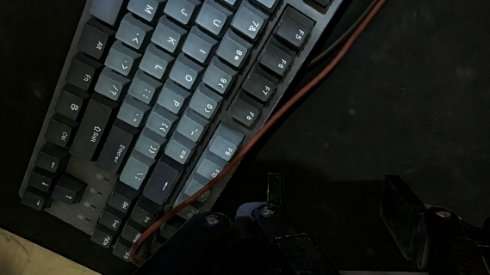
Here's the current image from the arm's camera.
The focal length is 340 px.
Measured along the approach axis, the fingertips are short of the keyboard cable at [347, 32] by 72 mm.
The red mouse cable at [309, 86] lies ahead of the gripper tips, along the gripper axis, by 68 mm.
Getting the TCP in line with the red mouse cable at [309, 86] takes 4 mm left and 41 mm up.
Depth aside, aligning with the keyboard cable at [347, 32] needs a move of 20 mm right and 75 mm up.
The along-axis distance from the fingertips to the point at [120, 259] works out to 113 mm.
